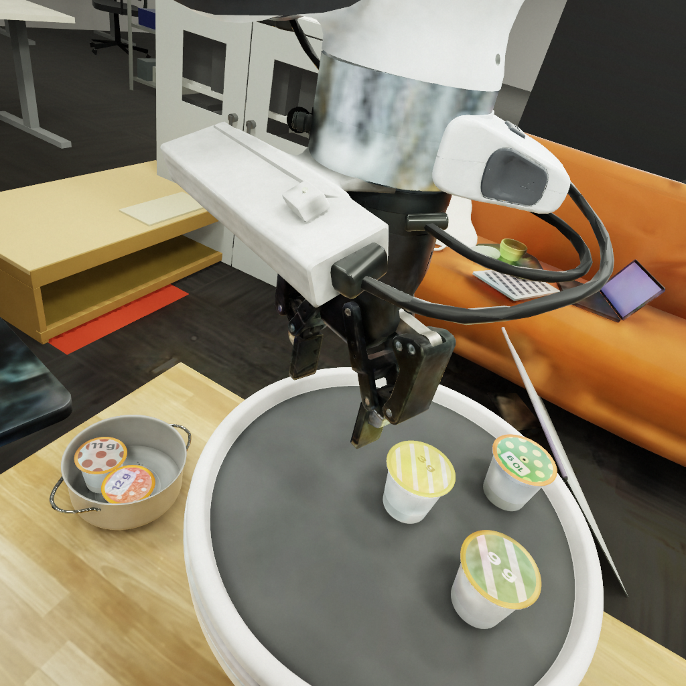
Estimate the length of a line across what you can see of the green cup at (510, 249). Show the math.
True span ~ 10.0 cm
Edge pixels: (500, 244), (523, 255)
Span in the image = sqrt((523 - 500)**2 + (255 - 244)**2) = 25 px
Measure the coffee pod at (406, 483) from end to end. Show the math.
True span ~ 5.9 cm
Edge pixels: (384, 507), (438, 450)
Span in the image = sqrt((438 - 384)**2 + (507 - 450)**2) = 79 px
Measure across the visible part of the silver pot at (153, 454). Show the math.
True span ~ 12.3 cm
Edge pixels: (63, 454), (180, 488)
Span in the image = sqrt((180 - 63)**2 + (488 - 454)**2) = 122 px
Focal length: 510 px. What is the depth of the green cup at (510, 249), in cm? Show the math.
Distance from the camera = focal length * true span / span in the image = 510 * 10.0 / 25 = 204.0 cm
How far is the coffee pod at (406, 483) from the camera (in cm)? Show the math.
Distance from the camera = focal length * true span / span in the image = 510 * 5.9 / 79 = 38.1 cm
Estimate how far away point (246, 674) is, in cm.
28.0
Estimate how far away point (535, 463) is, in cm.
39.4
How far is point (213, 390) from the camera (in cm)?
72.0
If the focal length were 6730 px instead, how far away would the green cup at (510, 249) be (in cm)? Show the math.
Distance from the camera = focal length * true span / span in the image = 6730 * 10.0 / 25 = 2692.0 cm
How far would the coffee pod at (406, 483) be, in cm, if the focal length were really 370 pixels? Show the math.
Distance from the camera = focal length * true span / span in the image = 370 * 5.9 / 79 = 27.6 cm
